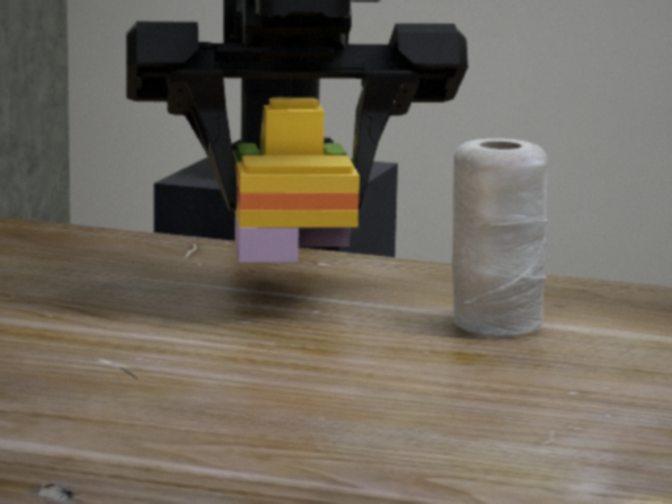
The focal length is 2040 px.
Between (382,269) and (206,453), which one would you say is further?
(382,269)

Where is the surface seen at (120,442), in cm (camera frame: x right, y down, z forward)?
(-9.6, 8.5, 91.0)

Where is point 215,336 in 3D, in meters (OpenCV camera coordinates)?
(-0.063, 0.045, 1.076)

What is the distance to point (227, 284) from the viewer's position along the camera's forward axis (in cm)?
118.0

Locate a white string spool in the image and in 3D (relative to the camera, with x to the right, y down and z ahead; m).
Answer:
[490,215], at (0.081, -0.019, 1.071)

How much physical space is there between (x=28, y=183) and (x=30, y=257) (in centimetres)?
100.3

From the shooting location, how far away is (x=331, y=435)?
3.041ft

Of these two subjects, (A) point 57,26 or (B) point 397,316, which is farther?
(A) point 57,26

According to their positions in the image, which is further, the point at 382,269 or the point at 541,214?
the point at 382,269

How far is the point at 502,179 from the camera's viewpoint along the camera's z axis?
106.6cm

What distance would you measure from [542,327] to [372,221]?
0.397 metres

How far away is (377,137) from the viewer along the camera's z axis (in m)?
1.116

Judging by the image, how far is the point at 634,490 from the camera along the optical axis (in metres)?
0.866

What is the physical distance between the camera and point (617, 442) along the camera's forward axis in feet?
3.034

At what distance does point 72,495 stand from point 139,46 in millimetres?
329

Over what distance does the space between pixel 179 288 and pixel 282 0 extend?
196 millimetres

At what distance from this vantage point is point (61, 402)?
96.4 cm

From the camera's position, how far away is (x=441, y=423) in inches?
37.25
